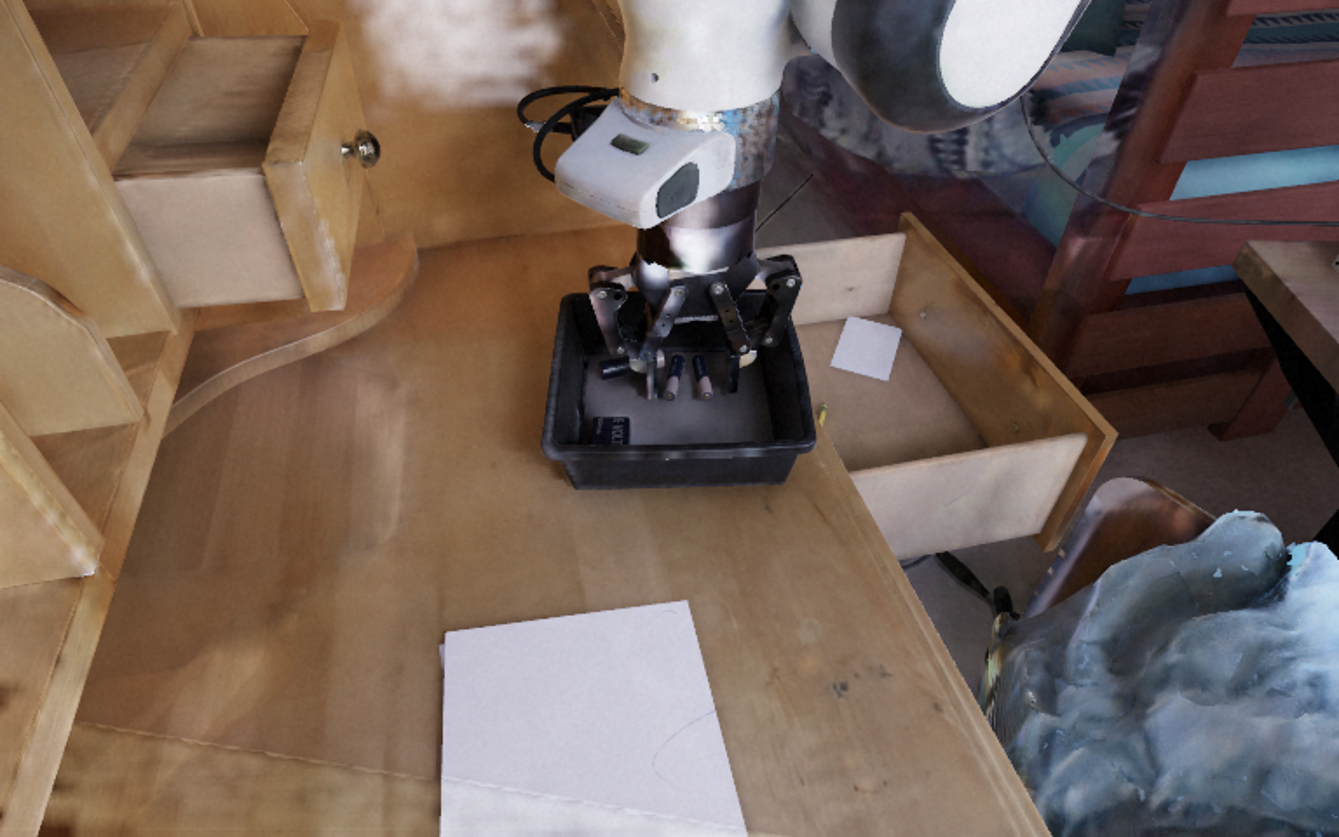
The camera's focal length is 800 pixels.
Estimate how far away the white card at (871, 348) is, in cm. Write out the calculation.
True size ~ 6.2 cm
Opposite edges: (839, 340), (894, 355)
Apparent size = sqrt((894 - 839)**2 + (355 - 340)**2) = 57 px
Distance = focal length * true size / apparent size = 800 * 6.2 / 57 = 87.0 cm
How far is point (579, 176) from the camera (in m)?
0.41
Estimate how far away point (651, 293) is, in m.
0.52
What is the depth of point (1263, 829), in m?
0.37
